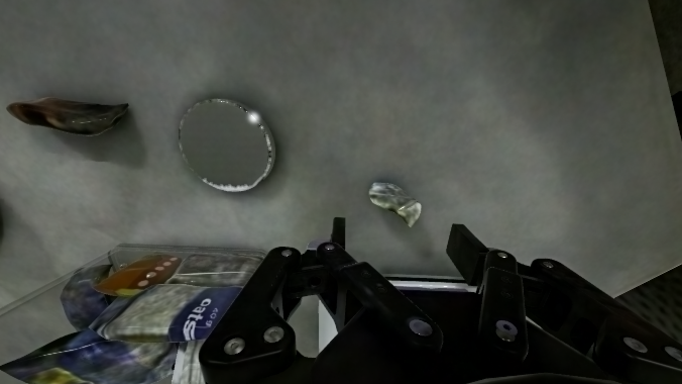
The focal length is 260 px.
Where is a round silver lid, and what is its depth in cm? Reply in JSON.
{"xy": [216, 155], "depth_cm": 18.3}
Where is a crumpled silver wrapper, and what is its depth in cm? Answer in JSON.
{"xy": [407, 207], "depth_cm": 17.5}
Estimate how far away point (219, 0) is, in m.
0.157
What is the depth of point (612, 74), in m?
0.182
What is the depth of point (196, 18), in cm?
16.0
